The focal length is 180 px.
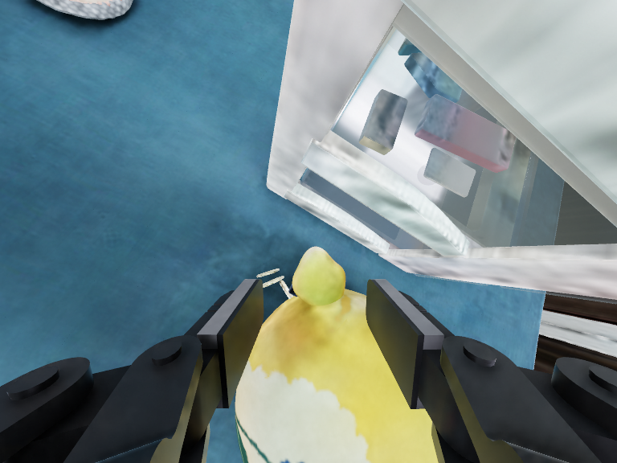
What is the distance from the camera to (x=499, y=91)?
0.035 meters

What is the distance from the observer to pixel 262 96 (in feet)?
0.513

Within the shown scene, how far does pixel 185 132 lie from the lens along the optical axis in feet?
0.450

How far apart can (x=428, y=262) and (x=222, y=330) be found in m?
0.131

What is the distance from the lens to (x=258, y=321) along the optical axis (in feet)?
0.249

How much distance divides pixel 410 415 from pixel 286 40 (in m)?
0.277

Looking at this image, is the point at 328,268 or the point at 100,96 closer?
the point at 328,268

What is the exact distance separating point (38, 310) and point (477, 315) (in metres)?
0.342

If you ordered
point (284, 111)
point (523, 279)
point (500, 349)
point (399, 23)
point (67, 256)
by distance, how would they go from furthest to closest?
point (500, 349) > point (67, 256) > point (523, 279) > point (284, 111) > point (399, 23)

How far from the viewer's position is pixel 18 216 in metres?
0.108

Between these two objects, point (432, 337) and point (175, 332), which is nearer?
point (432, 337)

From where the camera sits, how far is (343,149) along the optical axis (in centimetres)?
7.4

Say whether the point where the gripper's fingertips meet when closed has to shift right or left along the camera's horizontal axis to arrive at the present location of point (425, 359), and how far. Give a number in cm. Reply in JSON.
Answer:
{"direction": "right", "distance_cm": 2.6}

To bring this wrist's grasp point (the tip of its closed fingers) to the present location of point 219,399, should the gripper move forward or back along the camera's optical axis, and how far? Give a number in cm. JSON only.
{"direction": "back", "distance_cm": 3.3}

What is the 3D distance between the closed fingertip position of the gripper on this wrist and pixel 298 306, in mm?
23

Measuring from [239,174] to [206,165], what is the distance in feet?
0.079

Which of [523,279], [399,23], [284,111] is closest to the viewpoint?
[399,23]

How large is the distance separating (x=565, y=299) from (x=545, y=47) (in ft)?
2.039

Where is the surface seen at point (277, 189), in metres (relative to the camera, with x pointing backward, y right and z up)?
(-0.138, -0.024, 0.032)

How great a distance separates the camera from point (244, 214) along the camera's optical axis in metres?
0.141

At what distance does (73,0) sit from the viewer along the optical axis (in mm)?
119

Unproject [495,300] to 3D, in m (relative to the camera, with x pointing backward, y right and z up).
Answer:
(-0.194, 0.200, -0.074)

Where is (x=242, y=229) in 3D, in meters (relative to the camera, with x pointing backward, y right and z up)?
(-0.139, -0.051, 0.002)

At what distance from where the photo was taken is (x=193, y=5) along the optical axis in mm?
151

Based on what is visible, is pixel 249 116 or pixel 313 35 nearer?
pixel 313 35

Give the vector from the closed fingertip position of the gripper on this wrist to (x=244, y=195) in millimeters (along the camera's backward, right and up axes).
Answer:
(-63, -53, 60)

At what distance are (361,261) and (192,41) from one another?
22.9 cm
